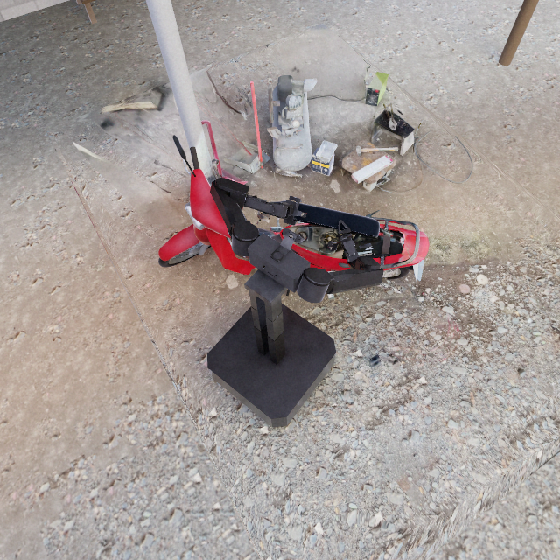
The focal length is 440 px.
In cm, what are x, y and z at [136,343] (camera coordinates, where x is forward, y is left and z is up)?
(296.8, 95.9, -42.5)

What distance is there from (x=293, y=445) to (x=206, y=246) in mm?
1348

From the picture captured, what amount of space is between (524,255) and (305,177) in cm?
177.3

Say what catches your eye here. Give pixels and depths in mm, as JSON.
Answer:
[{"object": "upturned motorcycle seat", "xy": [316, 214], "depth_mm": 2368}, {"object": "tall grey pole", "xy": [175, 59], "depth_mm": 2468}, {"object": "red motorcycle", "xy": [205, 232], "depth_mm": 2526}, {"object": "grey air compressor", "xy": [291, 145], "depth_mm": 3407}, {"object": "grey dustpan", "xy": [248, 162], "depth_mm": 3802}]

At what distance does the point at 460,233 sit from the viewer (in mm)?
3333

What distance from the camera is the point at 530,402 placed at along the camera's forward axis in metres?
2.69

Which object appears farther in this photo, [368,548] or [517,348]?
[517,348]

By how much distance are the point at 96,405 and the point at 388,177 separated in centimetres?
276.4

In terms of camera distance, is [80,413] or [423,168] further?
[423,168]

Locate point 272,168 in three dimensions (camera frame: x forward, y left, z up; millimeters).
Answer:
(3766, 63, 949)

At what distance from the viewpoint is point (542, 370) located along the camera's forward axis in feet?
9.13

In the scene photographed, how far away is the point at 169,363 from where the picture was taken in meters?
2.89

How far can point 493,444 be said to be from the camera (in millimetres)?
2575

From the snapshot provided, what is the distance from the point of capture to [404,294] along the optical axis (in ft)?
10.22

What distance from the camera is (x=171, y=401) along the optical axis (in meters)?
2.76

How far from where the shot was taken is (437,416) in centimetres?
266.6

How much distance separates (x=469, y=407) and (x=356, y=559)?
1.08m

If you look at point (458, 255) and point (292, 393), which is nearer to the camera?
point (292, 393)
